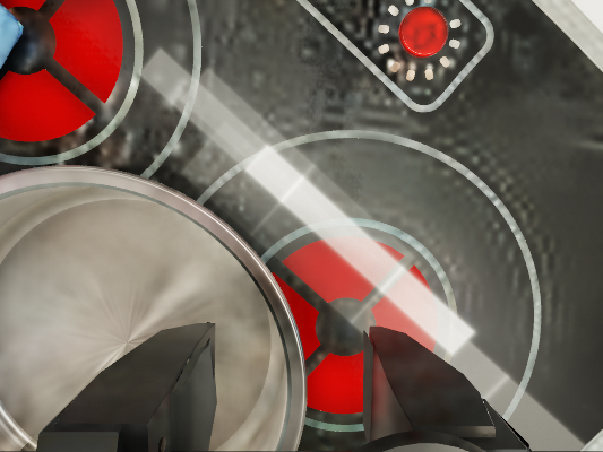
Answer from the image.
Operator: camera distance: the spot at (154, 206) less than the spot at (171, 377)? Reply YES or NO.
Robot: NO
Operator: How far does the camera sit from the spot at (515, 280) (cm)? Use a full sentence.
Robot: The image puts the spot at (515, 280) at a depth of 13.3 cm.
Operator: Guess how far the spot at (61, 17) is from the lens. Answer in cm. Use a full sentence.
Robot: The distance from the camera to the spot at (61, 17) is 12.2 cm.
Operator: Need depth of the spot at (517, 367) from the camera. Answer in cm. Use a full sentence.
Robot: The camera sees the spot at (517, 367) at a depth of 13.6 cm.
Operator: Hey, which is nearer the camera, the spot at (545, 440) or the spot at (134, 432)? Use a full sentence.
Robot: Of the spot at (545, 440) and the spot at (134, 432), the shallower in depth is the spot at (134, 432).
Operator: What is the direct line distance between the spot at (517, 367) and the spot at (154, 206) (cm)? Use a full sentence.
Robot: The distance of the spot at (517, 367) from the spot at (154, 206) is about 11.0 cm.
